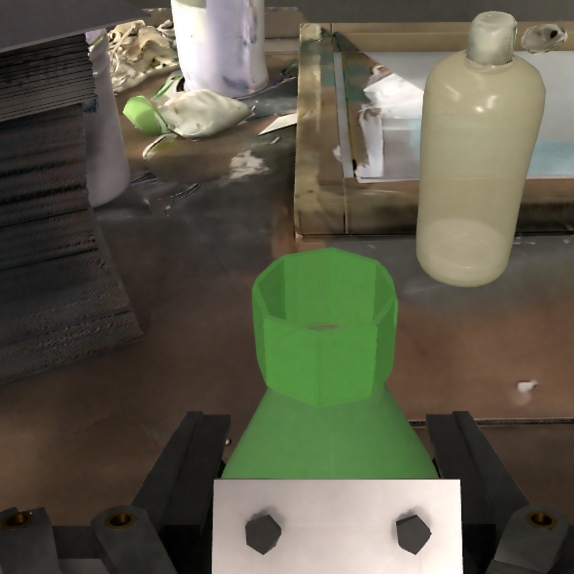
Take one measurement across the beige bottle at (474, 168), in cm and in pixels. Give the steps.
Actual size ≈ 7.8 cm
Opposite edges: (419, 163), (527, 174)
Apparent size = √((527 - 419)² + (174 - 163)²) = 109 px
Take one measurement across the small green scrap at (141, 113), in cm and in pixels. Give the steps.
Actual size ≈ 4.9 cm
Opposite edges: (129, 99), (160, 133)
Apparent size = √((160 - 129)² + (133 - 99)²) = 46 px
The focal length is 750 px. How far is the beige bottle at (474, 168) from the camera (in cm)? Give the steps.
Distance = focal length × actual size / apparent size = 750 × 7.8 / 109 = 53.7 cm
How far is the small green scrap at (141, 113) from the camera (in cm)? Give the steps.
Distance = focal length × actual size / apparent size = 750 × 4.9 / 46 = 79.9 cm
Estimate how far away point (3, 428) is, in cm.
48.7
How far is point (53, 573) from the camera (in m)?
0.131
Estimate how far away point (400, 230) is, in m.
0.666
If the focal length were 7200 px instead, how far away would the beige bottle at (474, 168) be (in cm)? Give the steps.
Distance = focal length × actual size / apparent size = 7200 × 7.8 / 109 = 515.2 cm
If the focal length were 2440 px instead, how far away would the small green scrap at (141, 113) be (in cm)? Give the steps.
Distance = focal length × actual size / apparent size = 2440 × 4.9 / 46 = 259.9 cm
